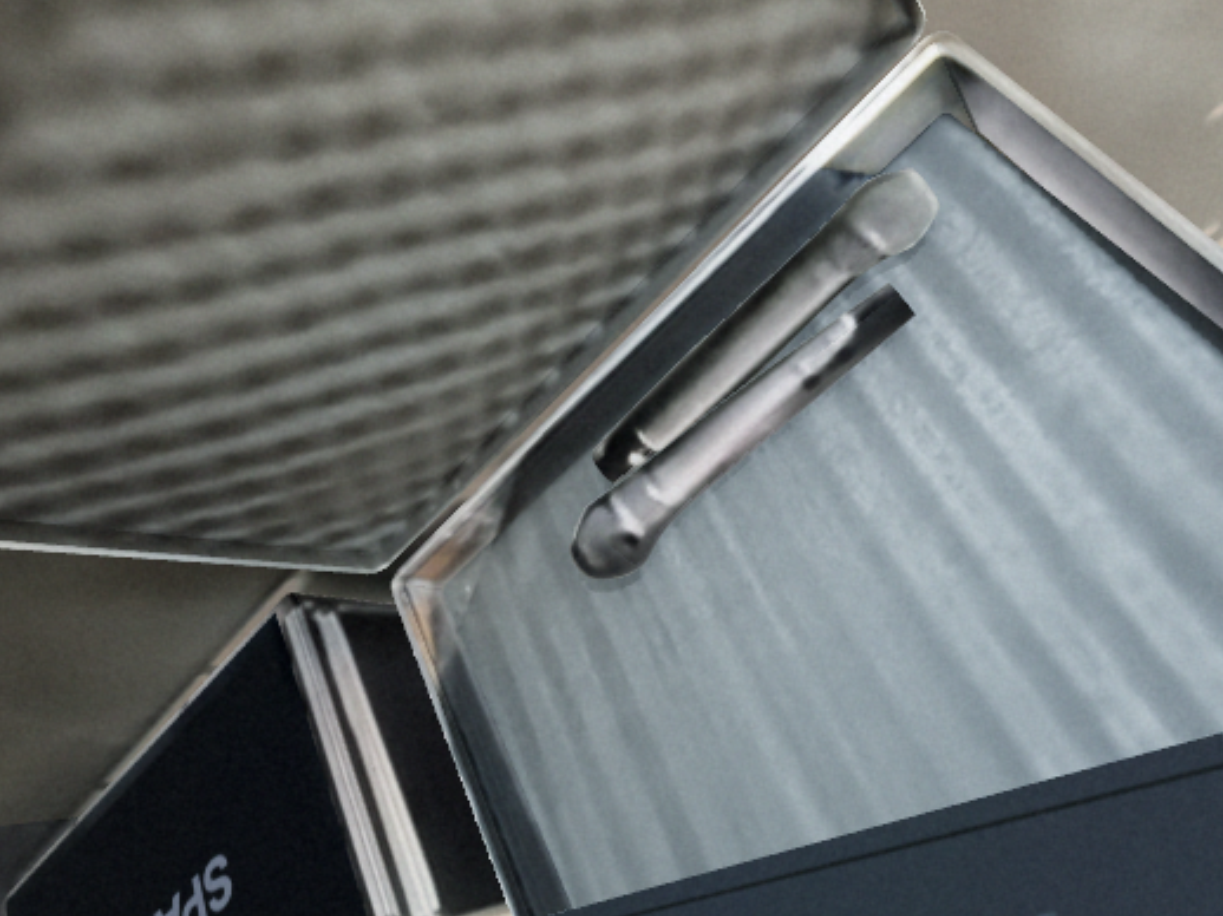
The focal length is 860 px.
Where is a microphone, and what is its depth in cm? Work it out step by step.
Location: (643, 501)
Opposite edges: (578, 568), (889, 283)
Apparent size = √((889 - 578)² + (568 - 283)²) = 422 px
True size ≈ 26.1 cm
Depth = focal length · true size / apparent size = 860 · 26.1 / 422 = 53.2 cm
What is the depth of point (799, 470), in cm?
53.9
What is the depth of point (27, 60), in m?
0.309
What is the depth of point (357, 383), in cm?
51.9
